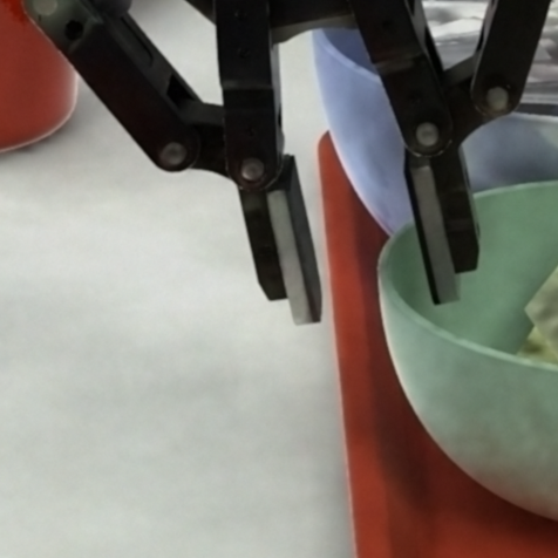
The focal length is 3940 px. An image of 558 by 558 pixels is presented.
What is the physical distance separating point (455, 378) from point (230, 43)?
93 millimetres

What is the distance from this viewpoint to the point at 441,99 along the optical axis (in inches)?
35.89

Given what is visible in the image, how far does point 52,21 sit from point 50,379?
13.9cm

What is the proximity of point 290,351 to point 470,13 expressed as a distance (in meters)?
0.103

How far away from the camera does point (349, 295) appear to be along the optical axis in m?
1.035

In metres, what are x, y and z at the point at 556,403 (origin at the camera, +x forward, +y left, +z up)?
(0.894, -0.063, -0.028)

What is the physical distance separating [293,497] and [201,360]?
8.3cm

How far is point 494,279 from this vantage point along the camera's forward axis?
3.251 feet

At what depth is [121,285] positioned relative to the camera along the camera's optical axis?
3.529 feet

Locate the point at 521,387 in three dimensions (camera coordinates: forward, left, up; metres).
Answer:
(0.896, -0.055, -0.025)

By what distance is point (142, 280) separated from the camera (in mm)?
1079

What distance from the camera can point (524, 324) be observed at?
99.4 centimetres

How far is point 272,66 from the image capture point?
0.910 m

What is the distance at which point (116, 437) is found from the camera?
0.988 metres

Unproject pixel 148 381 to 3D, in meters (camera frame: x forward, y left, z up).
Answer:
(1.019, 0.034, -0.026)

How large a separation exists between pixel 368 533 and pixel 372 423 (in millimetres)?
59

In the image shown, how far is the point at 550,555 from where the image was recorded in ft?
3.035

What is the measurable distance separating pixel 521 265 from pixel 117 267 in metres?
0.140
